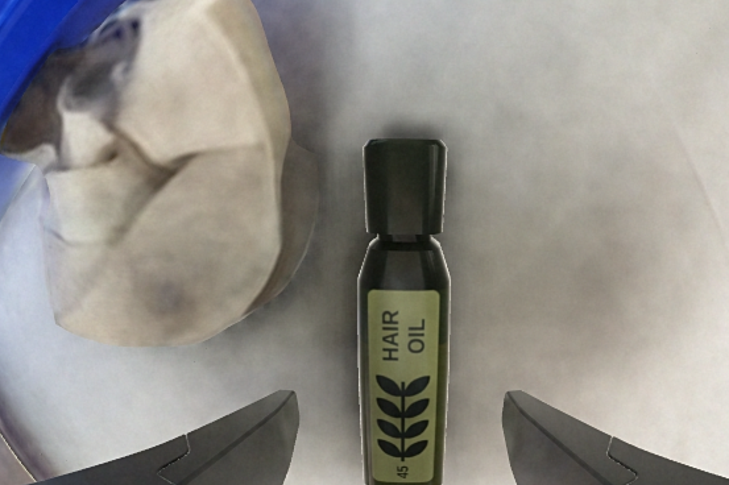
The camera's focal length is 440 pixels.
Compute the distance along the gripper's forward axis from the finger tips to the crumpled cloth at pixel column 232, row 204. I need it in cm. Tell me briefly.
0.9 cm in the pointing direction.
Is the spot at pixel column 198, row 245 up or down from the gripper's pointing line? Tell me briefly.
The gripper should go up.
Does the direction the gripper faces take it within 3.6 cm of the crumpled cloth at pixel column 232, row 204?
no
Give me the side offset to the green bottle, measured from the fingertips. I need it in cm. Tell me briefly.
Roughly 0.5 cm right.
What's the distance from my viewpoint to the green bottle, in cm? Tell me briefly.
Roughly 11.6 cm from the viewpoint.
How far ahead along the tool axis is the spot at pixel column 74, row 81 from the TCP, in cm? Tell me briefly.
Still 0.9 cm.
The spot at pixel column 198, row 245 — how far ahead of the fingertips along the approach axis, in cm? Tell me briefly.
The spot at pixel column 198, row 245 is 0.9 cm ahead.
